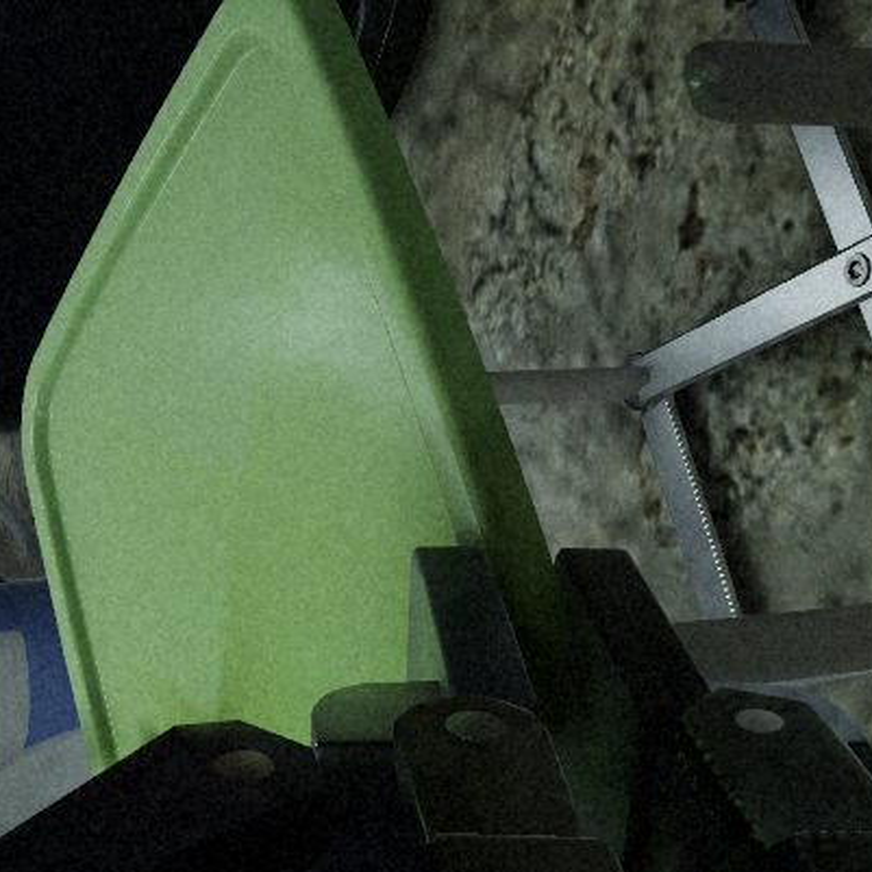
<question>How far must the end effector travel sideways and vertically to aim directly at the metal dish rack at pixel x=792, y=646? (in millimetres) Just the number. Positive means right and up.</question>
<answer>[58, -37]</answer>
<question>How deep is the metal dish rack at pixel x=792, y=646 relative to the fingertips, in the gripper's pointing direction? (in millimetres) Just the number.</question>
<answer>75</answer>
